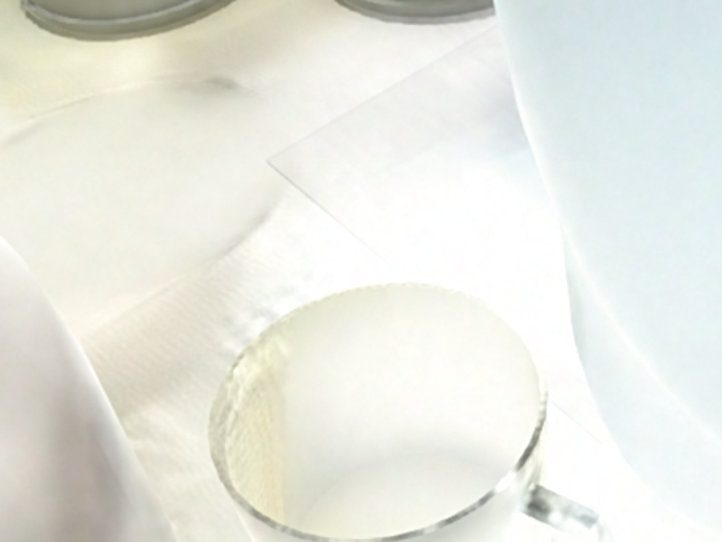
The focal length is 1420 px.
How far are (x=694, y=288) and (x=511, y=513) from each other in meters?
0.161

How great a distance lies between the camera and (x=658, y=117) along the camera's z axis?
0.195 meters

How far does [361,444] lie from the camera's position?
17.37 inches

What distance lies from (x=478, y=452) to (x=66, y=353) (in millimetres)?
218

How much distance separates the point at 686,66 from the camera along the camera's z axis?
183mm

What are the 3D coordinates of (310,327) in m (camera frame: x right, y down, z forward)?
(-0.015, 0.016, 0.408)

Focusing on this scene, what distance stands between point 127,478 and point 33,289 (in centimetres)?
3.9

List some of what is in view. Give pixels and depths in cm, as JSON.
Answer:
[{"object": "off-white cylinder", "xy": [419, 383], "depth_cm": 42.7}]

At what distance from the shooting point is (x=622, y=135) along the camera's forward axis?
0.207 metres

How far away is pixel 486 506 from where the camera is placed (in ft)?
1.131

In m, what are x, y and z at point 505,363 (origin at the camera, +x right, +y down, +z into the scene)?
(0.041, 0.026, 0.398)

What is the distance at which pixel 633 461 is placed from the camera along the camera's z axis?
28.9cm

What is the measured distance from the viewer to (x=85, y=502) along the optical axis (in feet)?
0.761

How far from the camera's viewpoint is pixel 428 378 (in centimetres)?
42.5
